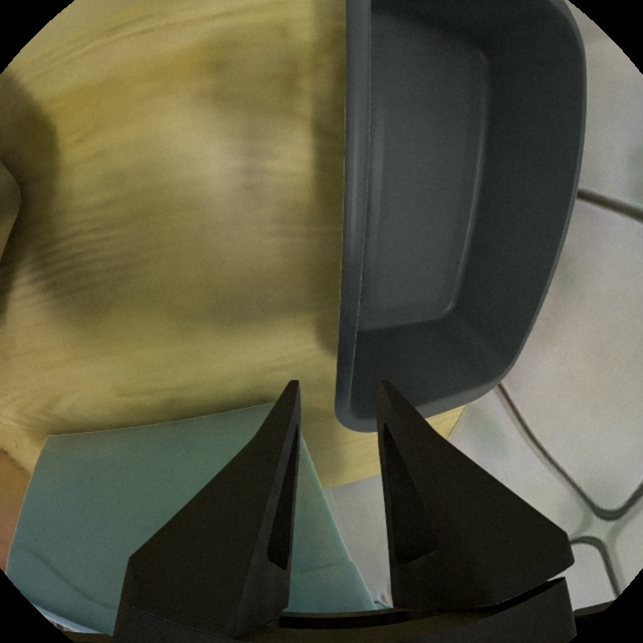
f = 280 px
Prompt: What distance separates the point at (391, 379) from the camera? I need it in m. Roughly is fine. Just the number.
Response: 0.16

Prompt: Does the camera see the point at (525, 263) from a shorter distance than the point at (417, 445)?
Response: No.

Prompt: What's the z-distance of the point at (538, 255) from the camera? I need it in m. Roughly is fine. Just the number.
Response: 0.12

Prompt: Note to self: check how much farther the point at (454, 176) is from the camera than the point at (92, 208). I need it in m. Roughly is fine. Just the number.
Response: 0.04

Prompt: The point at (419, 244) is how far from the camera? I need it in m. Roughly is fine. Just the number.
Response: 0.15

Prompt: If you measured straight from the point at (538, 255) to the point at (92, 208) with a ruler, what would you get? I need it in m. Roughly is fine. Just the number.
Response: 0.24

